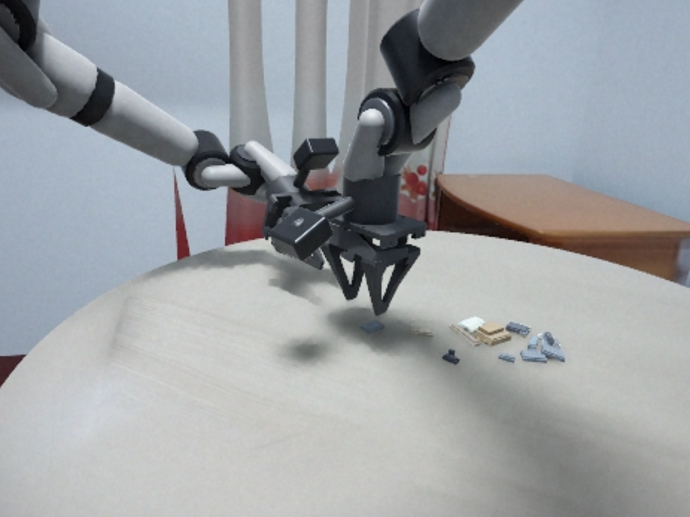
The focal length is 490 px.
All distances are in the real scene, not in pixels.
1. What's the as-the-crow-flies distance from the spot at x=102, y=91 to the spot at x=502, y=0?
417 millimetres
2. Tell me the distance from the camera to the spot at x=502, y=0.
304 millimetres
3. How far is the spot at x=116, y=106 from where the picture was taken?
539 millimetres
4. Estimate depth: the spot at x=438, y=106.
392 millimetres
